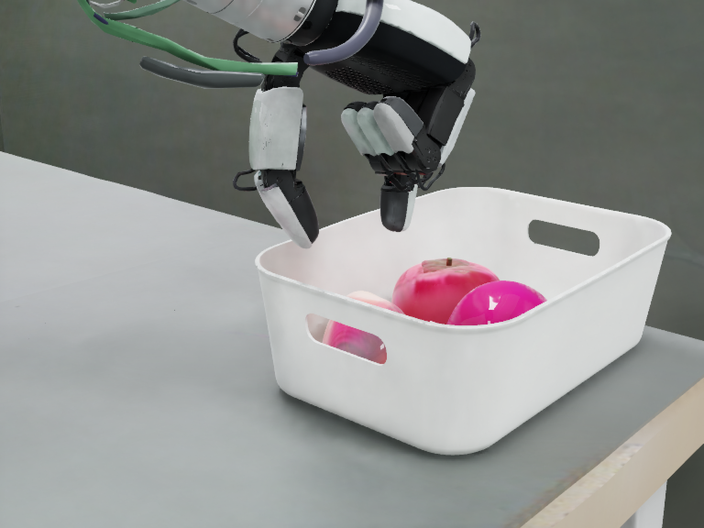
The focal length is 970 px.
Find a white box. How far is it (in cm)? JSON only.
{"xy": [481, 405], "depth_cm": 57.9}
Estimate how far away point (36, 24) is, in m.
1.66
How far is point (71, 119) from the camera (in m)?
1.66
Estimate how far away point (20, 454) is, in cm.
60.6
